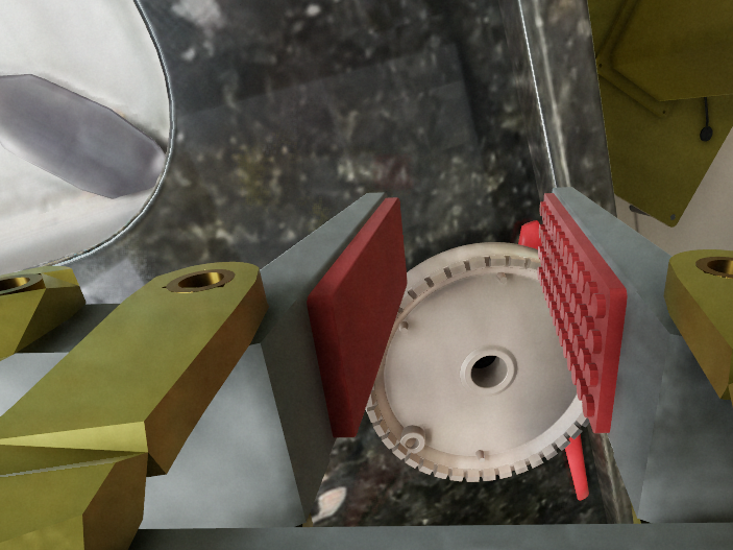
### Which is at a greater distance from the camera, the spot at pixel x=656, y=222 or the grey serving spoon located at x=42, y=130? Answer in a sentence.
The spot at pixel x=656, y=222 lies farther out.

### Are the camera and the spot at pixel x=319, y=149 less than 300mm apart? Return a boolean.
true

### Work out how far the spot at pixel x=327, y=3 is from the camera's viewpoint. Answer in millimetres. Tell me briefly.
Depth: 171mm.

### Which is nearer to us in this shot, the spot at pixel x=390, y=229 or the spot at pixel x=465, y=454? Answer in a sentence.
That's the spot at pixel x=390, y=229.

